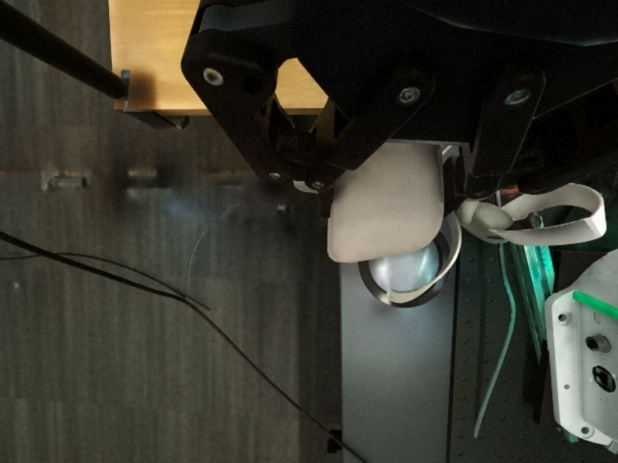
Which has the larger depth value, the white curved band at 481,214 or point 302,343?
point 302,343
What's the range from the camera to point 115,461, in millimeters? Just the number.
1258
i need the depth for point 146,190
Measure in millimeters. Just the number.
1135
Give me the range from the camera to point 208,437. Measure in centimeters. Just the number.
121.7
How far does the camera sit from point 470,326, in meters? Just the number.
0.344
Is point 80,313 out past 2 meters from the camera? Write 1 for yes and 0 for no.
0
